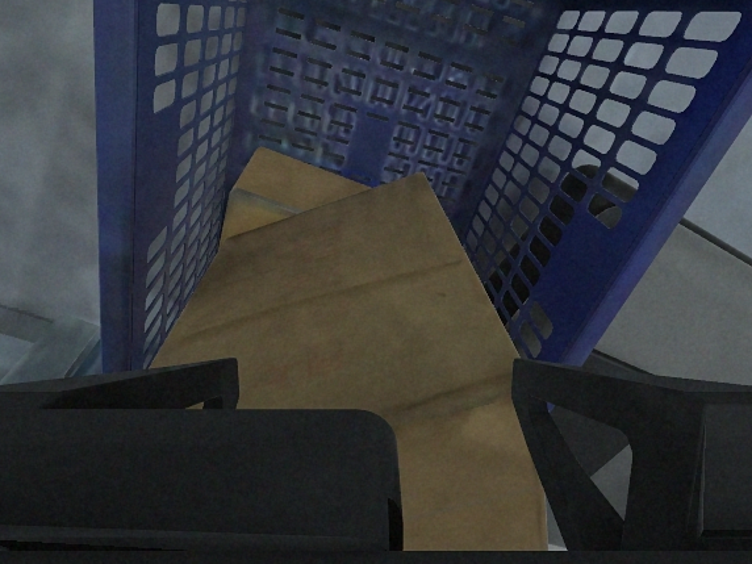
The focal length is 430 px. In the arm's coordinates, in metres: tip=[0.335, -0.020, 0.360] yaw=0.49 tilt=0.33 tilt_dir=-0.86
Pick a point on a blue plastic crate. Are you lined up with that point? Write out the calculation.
Blue plastic crate: at (128, 26)
Where the gripper would land: (351, 119)
Offset right in the picture ≈ -0.106 m
Offset up in the picture ≈ 0.099 m
Picture right, in the arm's axes = (cos(yaw), sin(yaw)) = (cos(0.49), sin(0.49)) = (0.882, 0.471)
Picture up, in the arm's axes = (-sin(yaw), cos(yaw)) = (-0.471, 0.882)
Move = offset right · picture right + offset up · picture up = -0.106 · (0.882, 0.471) + 0.099 · (-0.471, 0.882) = (-0.140, 0.037) m
Target = tip + move = (0.335, -0.020) + (-0.140, 0.037) = (0.195, 0.017) m
Length of the move = √((-0.140)² + 0.037²) = 0.145 m
Lined up (within 0.02 m)? 0.145 ≥ 0.02, so no
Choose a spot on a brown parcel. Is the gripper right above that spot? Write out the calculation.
Brown parcel: at (292, 188)
Where the gripper would land: (351, 119)
Offset right in the picture ≈ -0.060 m
Offset up in the picture ≈ -0.046 m
Picture right, in the arm's axes = (cos(yaw), sin(yaw)) = (cos(0.49), sin(0.49)) = (0.882, 0.471)
Picture up, in the arm's axes = (-sin(yaw), cos(yaw)) = (-0.471, 0.882)
Move = offset right · picture right + offset up · picture up = -0.060 · (0.882, 0.471) + (-0.046) · (-0.471, 0.882) = (-0.031, -0.069) m
Target = tip + move = (0.335, -0.020) + (-0.031, -0.069) = (0.304, -0.089) m
Length of the move = √((-0.031)² + (-0.069)²) = 0.076 m
Lined up (within 0.02 m)? 0.076 ≥ 0.02, so no
